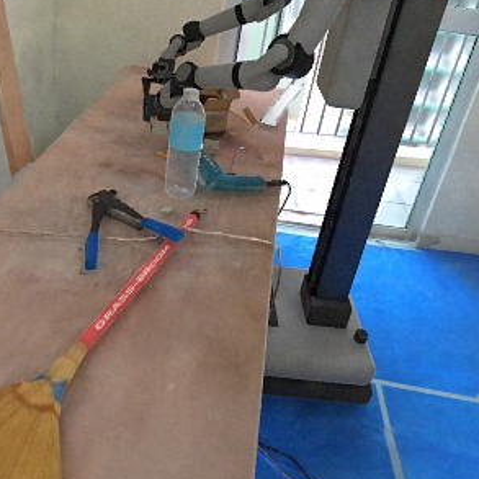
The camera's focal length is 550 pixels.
- Not the length, the width: how wide is the clear water bottle located at column 188, row 159?
- To fit around the clear water bottle located at column 188, row 159, the fingers should spread 0.07 m.
- Camera distance of the long silver metal channel located at column 272, row 111?
- Measured from the camera, the long silver metal channel located at column 272, row 111 is 1.82 m away.
